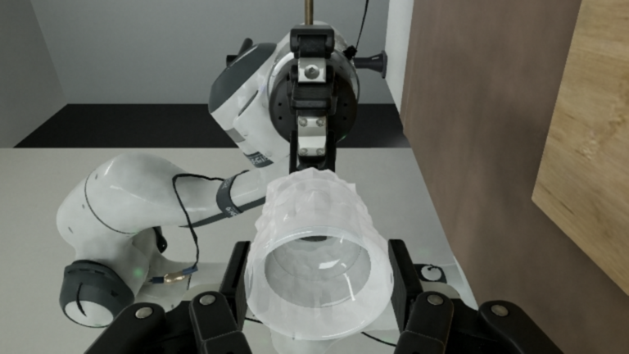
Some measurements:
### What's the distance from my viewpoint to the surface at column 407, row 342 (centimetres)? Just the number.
11

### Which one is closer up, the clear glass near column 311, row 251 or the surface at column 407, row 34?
clear glass near column 311, row 251

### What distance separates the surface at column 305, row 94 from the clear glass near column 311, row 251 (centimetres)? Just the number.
9

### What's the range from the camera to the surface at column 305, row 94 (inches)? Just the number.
9

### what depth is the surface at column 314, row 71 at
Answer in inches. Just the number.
10

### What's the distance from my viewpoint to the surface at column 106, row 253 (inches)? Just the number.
24

